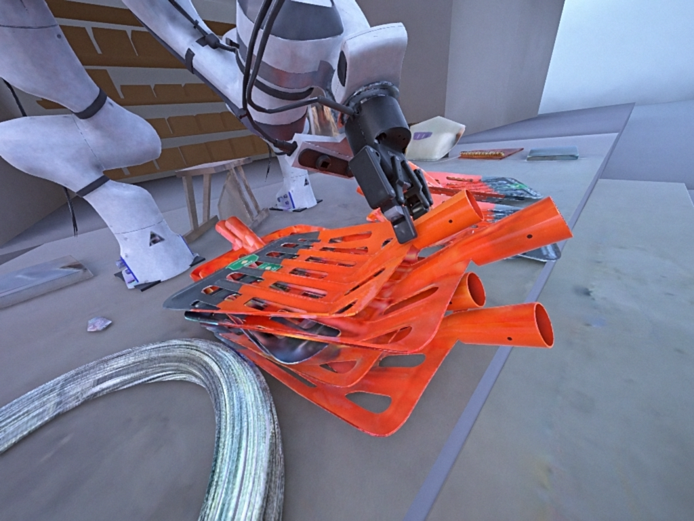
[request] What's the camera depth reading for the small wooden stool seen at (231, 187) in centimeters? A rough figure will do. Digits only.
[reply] 78
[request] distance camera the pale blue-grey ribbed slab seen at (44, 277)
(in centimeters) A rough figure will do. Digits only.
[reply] 67
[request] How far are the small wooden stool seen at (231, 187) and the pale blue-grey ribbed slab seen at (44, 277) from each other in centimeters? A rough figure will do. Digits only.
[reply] 58
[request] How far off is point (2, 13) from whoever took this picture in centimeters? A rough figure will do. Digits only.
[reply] 33
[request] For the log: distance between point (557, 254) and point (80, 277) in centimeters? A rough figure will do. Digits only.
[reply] 124
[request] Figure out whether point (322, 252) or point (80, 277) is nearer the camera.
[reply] point (322, 252)
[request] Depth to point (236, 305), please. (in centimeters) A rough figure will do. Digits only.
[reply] 34
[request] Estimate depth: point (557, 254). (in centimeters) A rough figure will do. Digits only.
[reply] 47
